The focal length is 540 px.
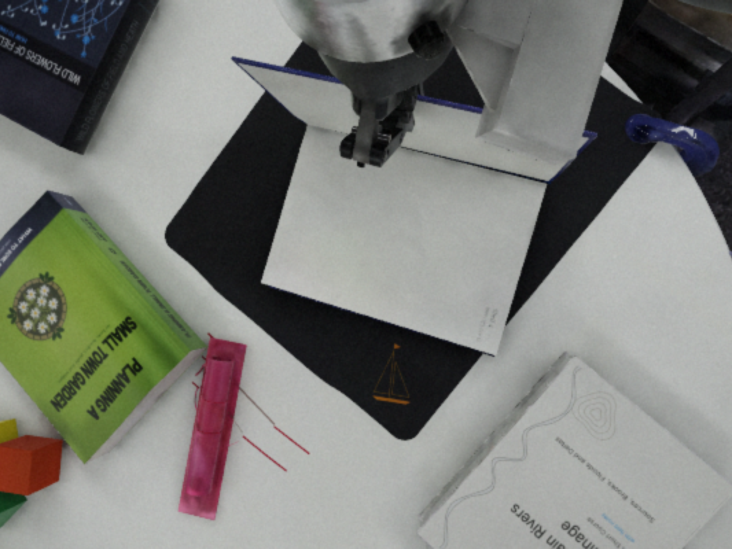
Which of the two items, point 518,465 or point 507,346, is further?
point 507,346

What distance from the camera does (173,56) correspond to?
0.635 meters

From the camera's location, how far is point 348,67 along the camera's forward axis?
247 millimetres

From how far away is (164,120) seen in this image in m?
0.634

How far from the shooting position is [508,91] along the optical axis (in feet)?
0.678

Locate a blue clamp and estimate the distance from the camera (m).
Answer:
[646,126], 0.533 m

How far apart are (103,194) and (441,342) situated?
1.435 ft

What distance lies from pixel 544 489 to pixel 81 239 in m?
0.554

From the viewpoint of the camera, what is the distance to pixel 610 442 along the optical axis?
509 mm

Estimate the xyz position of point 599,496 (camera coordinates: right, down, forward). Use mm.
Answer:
(220, 209, 509)

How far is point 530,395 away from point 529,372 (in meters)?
0.024

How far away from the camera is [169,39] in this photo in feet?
2.090

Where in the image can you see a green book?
(44, 321)

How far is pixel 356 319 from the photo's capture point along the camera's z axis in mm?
587

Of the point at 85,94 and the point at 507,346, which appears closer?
the point at 507,346

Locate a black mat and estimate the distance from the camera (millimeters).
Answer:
(335,346), 590 millimeters

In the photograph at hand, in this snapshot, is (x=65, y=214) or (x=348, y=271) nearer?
(x=348, y=271)

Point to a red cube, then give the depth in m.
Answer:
[25, 471], 0.590 m

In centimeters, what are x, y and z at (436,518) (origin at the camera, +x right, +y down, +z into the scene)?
(6.9, 24.1, 53.1)

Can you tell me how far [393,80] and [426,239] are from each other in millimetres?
298

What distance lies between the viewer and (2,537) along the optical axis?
2.120 ft
